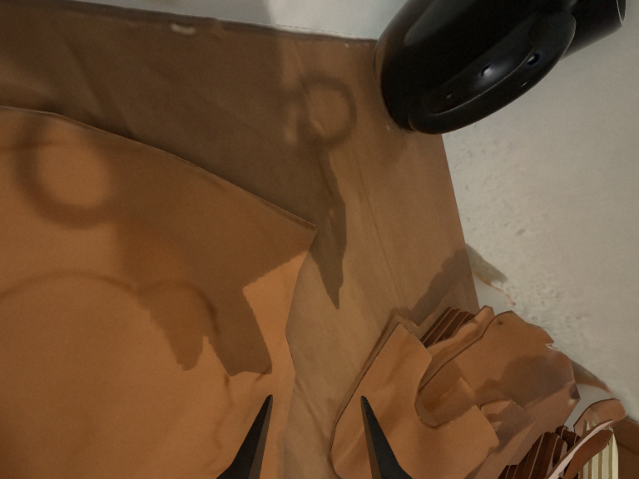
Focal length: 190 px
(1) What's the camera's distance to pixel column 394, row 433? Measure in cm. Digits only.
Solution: 13.4
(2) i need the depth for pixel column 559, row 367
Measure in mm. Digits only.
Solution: 178
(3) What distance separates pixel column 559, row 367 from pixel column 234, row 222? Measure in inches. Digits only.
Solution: 12.3
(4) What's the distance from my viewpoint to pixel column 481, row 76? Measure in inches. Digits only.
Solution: 4.3
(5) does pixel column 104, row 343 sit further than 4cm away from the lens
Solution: yes
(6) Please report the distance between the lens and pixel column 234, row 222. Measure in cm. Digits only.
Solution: 9.9
